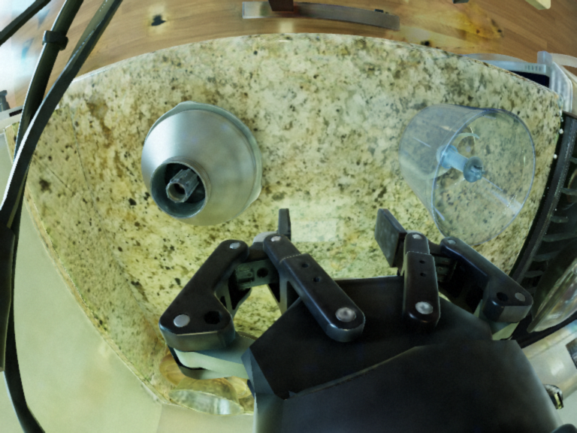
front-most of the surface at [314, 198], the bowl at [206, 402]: The surface at [314, 198]
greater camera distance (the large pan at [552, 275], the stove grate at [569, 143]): The large pan
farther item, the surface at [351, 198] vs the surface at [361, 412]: The surface at [351, 198]
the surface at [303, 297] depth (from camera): 3.2 in
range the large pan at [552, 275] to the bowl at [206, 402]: 28.6 in
